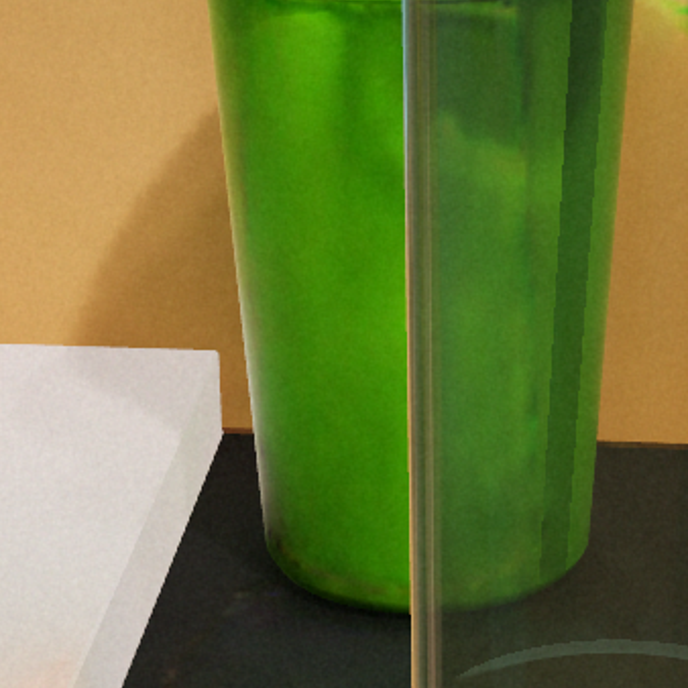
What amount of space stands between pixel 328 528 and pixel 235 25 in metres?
0.086

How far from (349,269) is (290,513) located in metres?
0.050

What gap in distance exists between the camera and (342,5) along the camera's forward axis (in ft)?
1.457

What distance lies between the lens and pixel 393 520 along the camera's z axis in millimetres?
477

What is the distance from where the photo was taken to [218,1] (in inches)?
18.26

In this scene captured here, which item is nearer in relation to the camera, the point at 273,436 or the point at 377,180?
the point at 377,180

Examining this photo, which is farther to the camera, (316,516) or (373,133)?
(316,516)

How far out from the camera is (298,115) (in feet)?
1.494

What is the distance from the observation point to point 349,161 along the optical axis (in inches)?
17.88

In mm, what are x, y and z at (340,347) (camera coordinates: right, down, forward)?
(0, 0, 468)

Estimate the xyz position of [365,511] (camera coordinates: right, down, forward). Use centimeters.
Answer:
(0.4, 2.8, 47.8)

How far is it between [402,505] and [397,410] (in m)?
0.017

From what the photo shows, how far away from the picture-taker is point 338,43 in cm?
44.7

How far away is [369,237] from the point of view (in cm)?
45.8

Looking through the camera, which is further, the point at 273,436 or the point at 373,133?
the point at 273,436

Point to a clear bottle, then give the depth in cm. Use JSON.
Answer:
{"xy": [642, 117], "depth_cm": 37.8}

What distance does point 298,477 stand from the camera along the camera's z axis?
1.588 ft

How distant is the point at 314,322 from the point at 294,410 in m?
0.018
